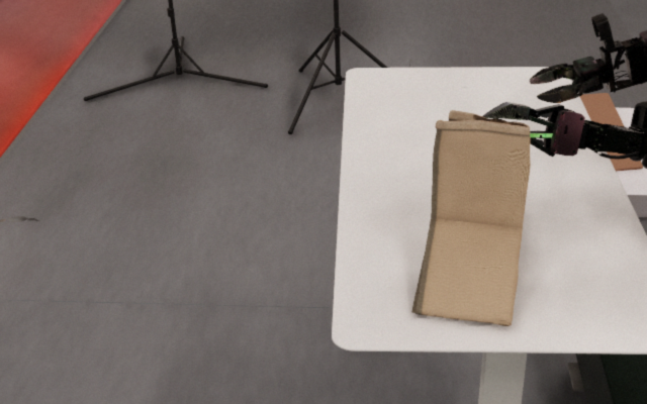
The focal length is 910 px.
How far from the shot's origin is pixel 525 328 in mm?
1529

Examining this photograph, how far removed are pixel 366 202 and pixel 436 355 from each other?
929mm

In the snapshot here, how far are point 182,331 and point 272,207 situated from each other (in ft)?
2.486

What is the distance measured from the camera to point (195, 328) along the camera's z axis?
2.820 metres

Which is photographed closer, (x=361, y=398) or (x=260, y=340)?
(x=361, y=398)

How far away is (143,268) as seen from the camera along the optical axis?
3.112m

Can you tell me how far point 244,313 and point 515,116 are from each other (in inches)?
57.91

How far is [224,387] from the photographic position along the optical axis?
2.589 meters

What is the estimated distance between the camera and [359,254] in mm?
1732

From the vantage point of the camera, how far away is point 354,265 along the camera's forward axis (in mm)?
1701

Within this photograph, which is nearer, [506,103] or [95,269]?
[506,103]

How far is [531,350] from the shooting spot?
1480mm

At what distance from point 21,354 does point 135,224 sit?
0.744 m

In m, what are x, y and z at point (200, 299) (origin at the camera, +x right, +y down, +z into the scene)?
(-0.397, 0.315, 2.948)

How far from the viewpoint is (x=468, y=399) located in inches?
98.83

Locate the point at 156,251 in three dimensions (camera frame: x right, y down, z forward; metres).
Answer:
(-0.586, 0.175, 3.193)

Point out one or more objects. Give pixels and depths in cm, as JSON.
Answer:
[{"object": "long tan folded strip", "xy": [492, 170], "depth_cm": 162.2}]

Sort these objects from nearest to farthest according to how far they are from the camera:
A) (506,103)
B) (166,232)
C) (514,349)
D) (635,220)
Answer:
(514,349) < (506,103) < (635,220) < (166,232)
